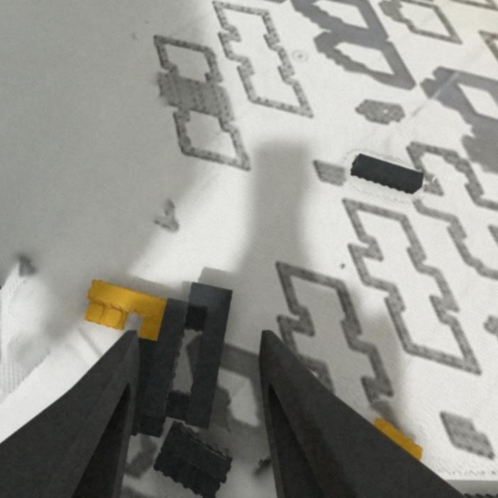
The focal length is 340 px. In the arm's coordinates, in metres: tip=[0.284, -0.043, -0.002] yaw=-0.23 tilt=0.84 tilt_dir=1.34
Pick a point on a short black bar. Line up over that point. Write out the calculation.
Short black bar: at (395, 179)
Spot straight below the gripper: (199, 347)
Offset right in the image ≈ 0.086 m
Offset up in the image ≈ 0.070 m
Image right, in the arm's axes = (cos(yaw), sin(yaw)) = (cos(-0.23), sin(-0.23)) = (0.974, -0.228)
Image up, in the arm's axes = (-sin(yaw), cos(yaw)) = (0.228, 0.974)
Move = offset right × image right + offset up × image up = 0.086 × (0.974, -0.228) + 0.070 × (0.228, 0.974) = (0.100, 0.049) m
Target = tip + move = (0.284, -0.043) + (0.100, 0.049) = (0.384, 0.006) m
Length of the move = √(0.100² + 0.049²) = 0.111 m
Lined up before the move (within 0.02 m)? 0.111 ≥ 0.02, so no
